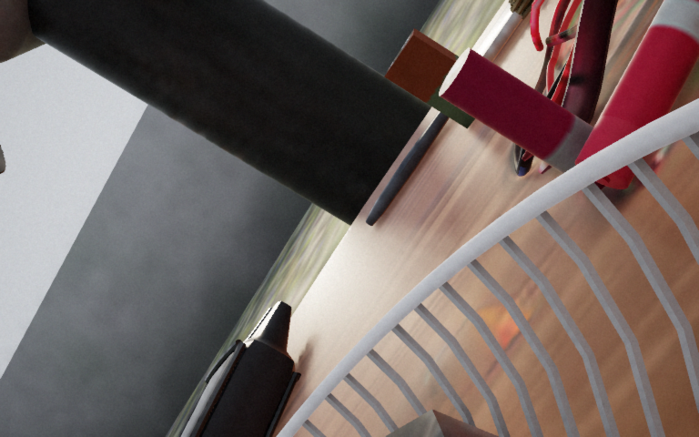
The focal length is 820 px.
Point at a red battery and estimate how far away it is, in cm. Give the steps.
Position in the image: (525, 107)
Edges: (501, 135), (531, 87)
Span in pixels = √((531 - 501)² + (135 - 87)²) = 57 px
True span ≈ 1.4 cm
Depth = focal length × true span / span in pixels = 820 × 1.4 / 57 = 20.1 cm
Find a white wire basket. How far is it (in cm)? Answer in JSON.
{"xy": [600, 164], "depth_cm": 9.6}
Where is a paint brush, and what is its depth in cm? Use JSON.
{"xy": [437, 122], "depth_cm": 44.8}
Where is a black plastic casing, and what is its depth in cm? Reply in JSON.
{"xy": [259, 370], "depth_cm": 43.4}
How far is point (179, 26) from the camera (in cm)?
65.2
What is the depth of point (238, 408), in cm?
42.1
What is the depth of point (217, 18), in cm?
65.9
